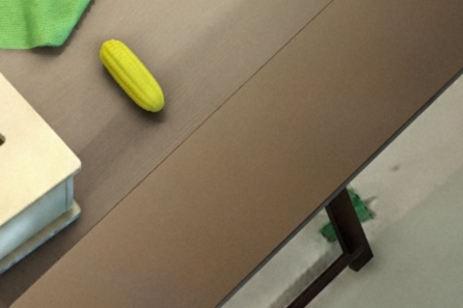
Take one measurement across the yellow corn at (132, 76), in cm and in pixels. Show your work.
Physical size ≈ 9.4 cm
Edges: (103, 42), (160, 109)
Size in the image = sqrt((160 - 103)^2 + (109 - 42)^2) = 88 px
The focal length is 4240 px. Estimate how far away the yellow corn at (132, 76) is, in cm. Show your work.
Depth = focal length * physical size / size in the image = 4240 * 9.4 / 88 = 452.9 cm
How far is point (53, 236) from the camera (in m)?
4.346
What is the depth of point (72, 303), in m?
4.174
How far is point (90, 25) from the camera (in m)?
4.456
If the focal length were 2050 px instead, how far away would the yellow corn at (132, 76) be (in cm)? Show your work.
Depth = focal length * physical size / size in the image = 2050 * 9.4 / 88 = 219.0 cm
